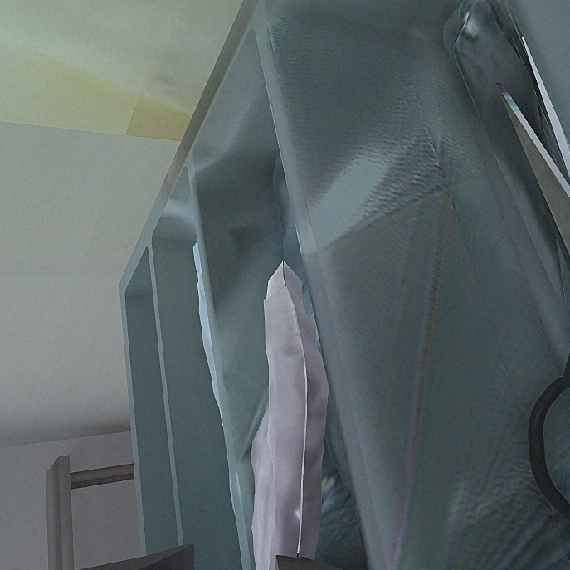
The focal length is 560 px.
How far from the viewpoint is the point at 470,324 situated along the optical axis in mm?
221

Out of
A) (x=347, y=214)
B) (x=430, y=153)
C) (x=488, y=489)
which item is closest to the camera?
(x=488, y=489)

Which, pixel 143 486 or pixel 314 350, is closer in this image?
pixel 314 350

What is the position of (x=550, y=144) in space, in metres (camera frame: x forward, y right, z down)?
(0.206, 0.098, -0.052)

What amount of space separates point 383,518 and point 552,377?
90 mm

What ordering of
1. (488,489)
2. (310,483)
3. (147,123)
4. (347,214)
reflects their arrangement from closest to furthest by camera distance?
(310,483)
(488,489)
(347,214)
(147,123)

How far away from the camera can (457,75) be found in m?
0.263

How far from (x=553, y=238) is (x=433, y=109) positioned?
0.298 ft

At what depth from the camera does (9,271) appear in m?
0.727

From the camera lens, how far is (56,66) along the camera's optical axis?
0.395 metres

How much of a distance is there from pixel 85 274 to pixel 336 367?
64.8 centimetres

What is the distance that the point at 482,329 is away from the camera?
222 millimetres

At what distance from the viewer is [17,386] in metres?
1.425

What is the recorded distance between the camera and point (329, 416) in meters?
0.295

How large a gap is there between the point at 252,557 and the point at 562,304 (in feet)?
0.595

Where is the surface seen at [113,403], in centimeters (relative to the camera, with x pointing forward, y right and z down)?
(197.6, -59.6, 41.2)

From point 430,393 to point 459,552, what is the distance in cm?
5.2

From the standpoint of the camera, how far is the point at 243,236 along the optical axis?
0.337 metres

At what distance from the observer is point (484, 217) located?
0.241 meters

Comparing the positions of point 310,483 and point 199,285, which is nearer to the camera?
point 310,483

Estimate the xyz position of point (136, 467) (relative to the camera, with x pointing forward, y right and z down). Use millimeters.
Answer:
(493, -129, 158)

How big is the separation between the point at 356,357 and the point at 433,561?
0.226ft

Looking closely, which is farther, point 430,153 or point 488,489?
point 430,153
